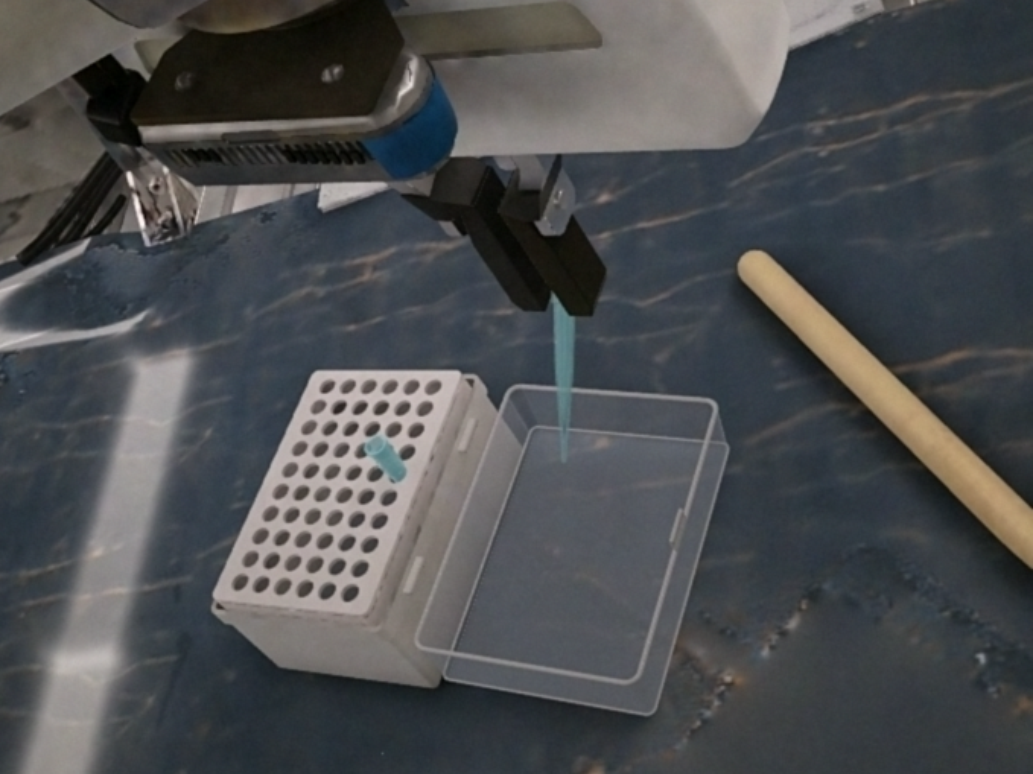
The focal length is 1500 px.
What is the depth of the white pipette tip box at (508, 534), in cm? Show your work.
Physical size ≈ 18.0 cm
Opposite edges: (254, 502), (698, 559)
Size in pixels = √((698 − 254)² + (559 − 502)²) = 448 px
Distance = focal length × physical size / size in pixels = 1500 × 18.0 / 448 = 60.3 cm
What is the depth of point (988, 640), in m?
0.498
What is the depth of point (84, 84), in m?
0.373
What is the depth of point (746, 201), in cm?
66.8
